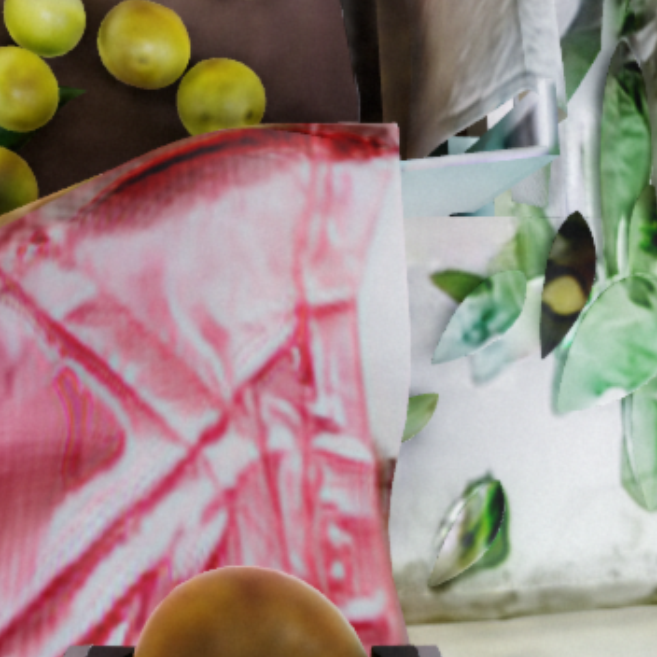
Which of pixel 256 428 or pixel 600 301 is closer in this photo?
pixel 256 428

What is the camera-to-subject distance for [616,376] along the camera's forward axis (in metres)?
0.373

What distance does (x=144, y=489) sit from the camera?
222 millimetres

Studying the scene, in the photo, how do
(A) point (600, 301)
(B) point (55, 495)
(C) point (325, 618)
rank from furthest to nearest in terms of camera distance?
(A) point (600, 301) > (B) point (55, 495) > (C) point (325, 618)

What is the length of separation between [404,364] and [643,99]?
0.732 feet

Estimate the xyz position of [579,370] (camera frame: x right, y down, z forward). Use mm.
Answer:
(119, 19, 370)

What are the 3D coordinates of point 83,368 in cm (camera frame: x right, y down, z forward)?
(-7.4, 1.2, 22.0)

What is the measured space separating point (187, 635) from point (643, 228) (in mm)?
318

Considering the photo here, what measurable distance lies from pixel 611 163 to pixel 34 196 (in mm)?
276

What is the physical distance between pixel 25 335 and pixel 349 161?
119mm

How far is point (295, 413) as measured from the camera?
0.250 m

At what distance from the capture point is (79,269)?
8.81 inches

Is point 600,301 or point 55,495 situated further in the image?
point 600,301

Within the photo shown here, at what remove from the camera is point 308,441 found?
0.817ft

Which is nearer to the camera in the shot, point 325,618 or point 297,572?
point 325,618

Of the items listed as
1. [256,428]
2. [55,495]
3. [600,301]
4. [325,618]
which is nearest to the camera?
[325,618]

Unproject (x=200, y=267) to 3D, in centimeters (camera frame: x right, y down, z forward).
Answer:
(-4.2, -2.0, 24.0)

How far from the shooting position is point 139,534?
0.719ft

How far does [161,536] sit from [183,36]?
0.671 feet

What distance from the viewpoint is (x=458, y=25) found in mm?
323

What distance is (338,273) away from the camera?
262 millimetres

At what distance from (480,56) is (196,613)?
0.809 ft

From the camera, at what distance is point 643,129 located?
1.286 feet
